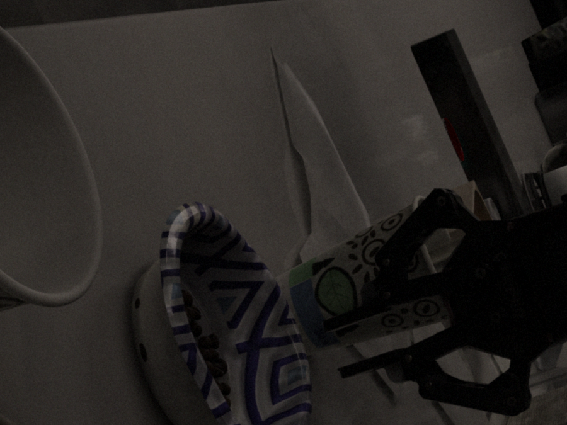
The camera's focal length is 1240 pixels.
what is distance between the flat napkin at 315,148 and the surface at 241,148
Use metres.
Answer: Measured point to point, the flat napkin at 315,148 and the surface at 241,148 are 0.158 m apart.
Depth check: which is nearer the camera, the surface at 184,179 or the flat napkin at 315,148?
Answer: Of the flat napkin at 315,148 and the surface at 184,179, the one nearer the lens is the surface at 184,179.
Find the distance between the surface at 109,274 and the camera. Use metres.
Answer: Along the camera's viewing axis, the surface at 109,274 is 0.629 m out.
I'm checking: the surface at 6,73 further than 0.3 m from the camera?
Answer: yes
Please determine whether the surface at 138,417 is closer to the camera than the surface at 145,211.
Answer: yes
depth of the surface at 241,148
Use metres.
Answer: From the viewpoint of this photo, the surface at 241,148 is 0.898 m away.
I need to know if the surface at 82,327 is closer than 0.4 m to the camera.
Answer: no
